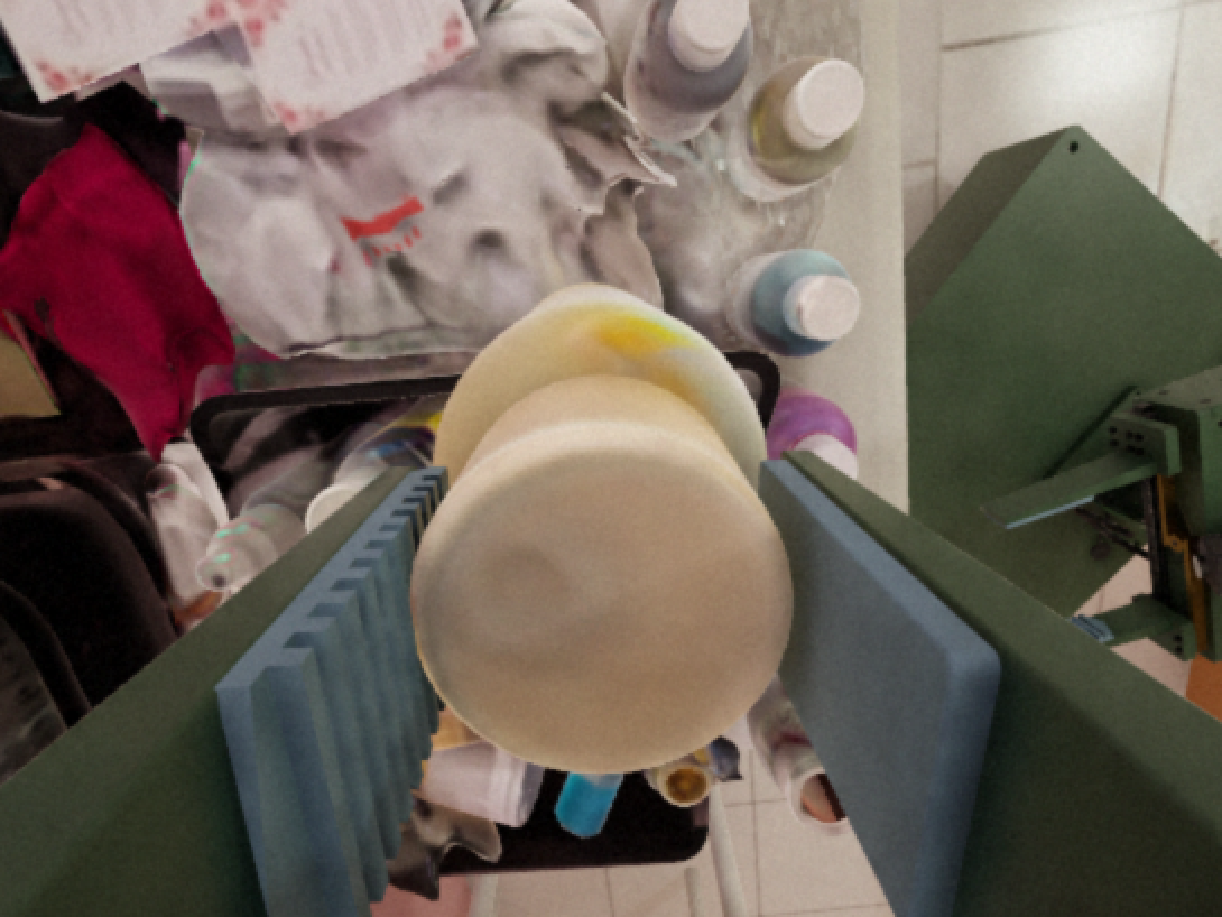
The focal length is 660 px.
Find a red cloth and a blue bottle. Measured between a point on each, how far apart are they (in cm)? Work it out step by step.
Red cloth: at (137, 299), depth: about 36.1 cm
Blue bottle: at (779, 274), depth: about 33.9 cm
Gap across the image: about 34.7 cm
Depth gap = 36.1 - 33.9 = 2.2 cm
Total distance = sqrt(gap across the image^2 + depth gap^2) = sqrt(34.7^2 + 2.2^2) = 34.8 cm
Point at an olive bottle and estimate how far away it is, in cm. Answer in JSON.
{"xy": [797, 167], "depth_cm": 31.9}
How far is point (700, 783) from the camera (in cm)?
42.2
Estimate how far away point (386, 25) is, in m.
0.309
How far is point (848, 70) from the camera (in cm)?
27.7
